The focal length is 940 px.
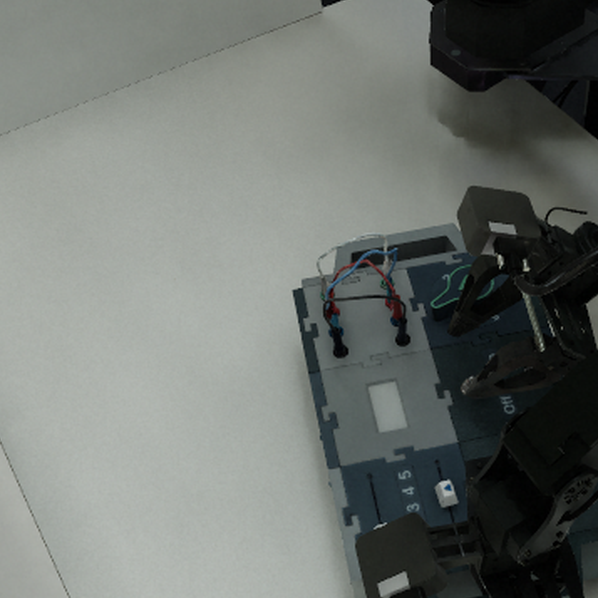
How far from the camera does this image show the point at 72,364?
3.194ft

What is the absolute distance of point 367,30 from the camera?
129.1 cm

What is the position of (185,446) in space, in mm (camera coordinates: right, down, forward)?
(-105, 138, 891)

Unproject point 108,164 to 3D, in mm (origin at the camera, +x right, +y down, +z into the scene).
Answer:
(-221, -156, 1167)

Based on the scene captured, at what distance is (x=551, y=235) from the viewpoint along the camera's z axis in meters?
0.67

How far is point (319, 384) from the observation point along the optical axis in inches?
31.94

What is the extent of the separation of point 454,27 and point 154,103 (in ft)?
1.31

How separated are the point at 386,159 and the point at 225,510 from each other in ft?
1.57

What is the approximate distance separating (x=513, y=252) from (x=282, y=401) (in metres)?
0.35

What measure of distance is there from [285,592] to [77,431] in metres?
0.27

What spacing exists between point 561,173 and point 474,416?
41.9 centimetres

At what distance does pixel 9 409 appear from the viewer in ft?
3.10

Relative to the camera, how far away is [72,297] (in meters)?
1.03

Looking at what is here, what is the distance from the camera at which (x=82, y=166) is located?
1.17 meters

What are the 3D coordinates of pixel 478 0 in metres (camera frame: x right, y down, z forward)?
(0.193, -0.319, 1.013)

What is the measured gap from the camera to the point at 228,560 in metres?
0.81

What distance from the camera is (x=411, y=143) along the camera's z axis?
1.13 m

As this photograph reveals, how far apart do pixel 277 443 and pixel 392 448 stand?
0.510ft
